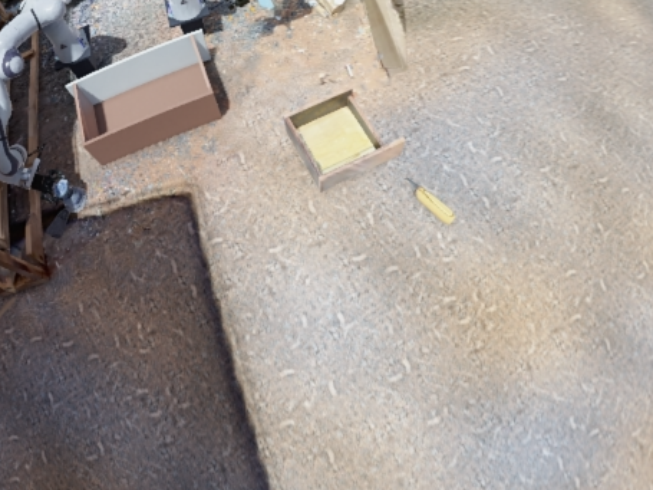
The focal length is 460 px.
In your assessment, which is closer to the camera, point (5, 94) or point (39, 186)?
point (5, 94)

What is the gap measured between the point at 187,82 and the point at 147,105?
22.2cm

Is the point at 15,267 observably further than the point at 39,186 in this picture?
No

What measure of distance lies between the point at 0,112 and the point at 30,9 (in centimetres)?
47.0

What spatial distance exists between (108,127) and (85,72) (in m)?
0.396

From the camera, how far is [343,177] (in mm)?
1875

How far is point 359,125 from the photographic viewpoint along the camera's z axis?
1.990m

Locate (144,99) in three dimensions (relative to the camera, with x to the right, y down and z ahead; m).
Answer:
(-0.866, -0.701, 2.025)

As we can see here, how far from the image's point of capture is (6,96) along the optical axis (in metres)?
1.497

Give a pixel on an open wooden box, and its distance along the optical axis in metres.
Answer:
(335,121), 1.994 metres

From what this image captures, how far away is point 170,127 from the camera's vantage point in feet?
6.219

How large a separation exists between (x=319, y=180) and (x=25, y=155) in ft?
4.164

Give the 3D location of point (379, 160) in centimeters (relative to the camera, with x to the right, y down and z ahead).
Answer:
(22.2, -35.1, 189.6)

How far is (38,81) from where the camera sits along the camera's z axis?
207.5 cm

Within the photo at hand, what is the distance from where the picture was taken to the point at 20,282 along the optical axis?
172.8 centimetres

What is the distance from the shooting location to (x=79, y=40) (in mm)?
1842

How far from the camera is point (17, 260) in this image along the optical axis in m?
1.567
